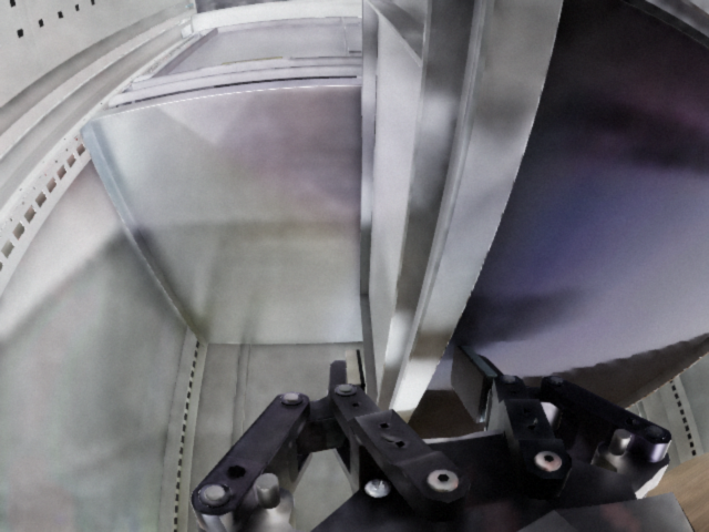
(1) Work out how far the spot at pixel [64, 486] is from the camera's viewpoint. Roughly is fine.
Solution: Around 11 inches.
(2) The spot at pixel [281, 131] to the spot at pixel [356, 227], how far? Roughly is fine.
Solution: Around 7 inches.
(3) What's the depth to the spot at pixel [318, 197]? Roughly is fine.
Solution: Around 19 inches.
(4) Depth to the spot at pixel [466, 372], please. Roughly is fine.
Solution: Around 6 inches.
